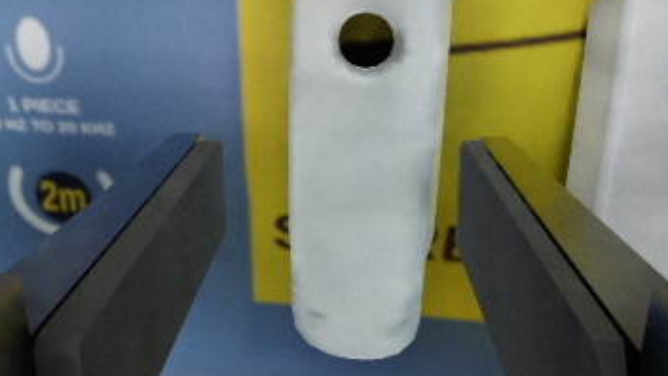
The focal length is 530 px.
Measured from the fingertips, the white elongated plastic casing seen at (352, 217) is 0.016 m away.
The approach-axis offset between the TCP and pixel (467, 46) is 0.024 m.
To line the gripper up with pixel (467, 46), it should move 0.022 m to the right and 0.017 m up.
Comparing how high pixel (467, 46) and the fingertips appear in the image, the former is higher.
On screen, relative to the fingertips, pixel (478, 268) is lower.
